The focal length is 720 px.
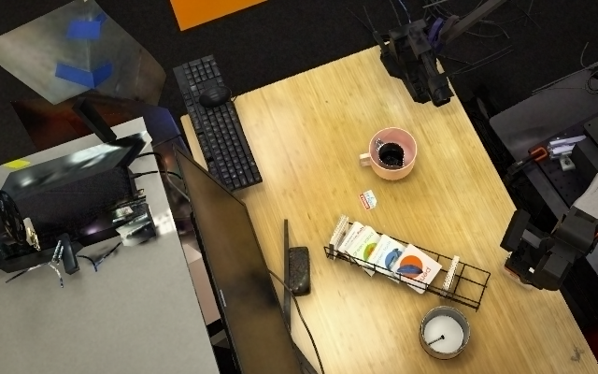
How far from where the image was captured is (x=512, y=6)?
118.71 inches

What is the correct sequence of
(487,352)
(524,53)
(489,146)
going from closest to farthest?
1. (487,352)
2. (489,146)
3. (524,53)

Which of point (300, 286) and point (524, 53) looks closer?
point (300, 286)

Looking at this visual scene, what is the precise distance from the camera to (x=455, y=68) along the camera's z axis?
292.6 cm

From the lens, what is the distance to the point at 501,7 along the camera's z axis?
3.02 metres

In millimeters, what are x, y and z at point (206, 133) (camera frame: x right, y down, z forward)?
(-256, -148, 1982)

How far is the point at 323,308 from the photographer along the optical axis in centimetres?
183.2

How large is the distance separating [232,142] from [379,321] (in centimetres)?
61.8

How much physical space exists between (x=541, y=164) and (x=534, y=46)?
113.5 centimetres

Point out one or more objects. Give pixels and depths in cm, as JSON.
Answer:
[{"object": "computer monitor", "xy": [262, 310], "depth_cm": 159.6}, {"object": "pink cup", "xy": [407, 144], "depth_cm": 195.1}, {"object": "black keyboard", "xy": [224, 122], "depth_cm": 199.4}, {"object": "silver metal container", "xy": [438, 316], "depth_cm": 177.0}]

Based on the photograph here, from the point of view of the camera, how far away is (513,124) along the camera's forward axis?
6.650 ft

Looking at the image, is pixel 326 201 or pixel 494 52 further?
pixel 494 52

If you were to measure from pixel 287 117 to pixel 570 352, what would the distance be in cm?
96.5

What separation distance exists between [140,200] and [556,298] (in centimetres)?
106.8

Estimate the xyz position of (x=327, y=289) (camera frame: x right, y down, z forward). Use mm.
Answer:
(73, 263, 1850)

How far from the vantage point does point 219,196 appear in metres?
1.67

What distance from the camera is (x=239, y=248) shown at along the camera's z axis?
1.65m

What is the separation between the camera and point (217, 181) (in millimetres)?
1707
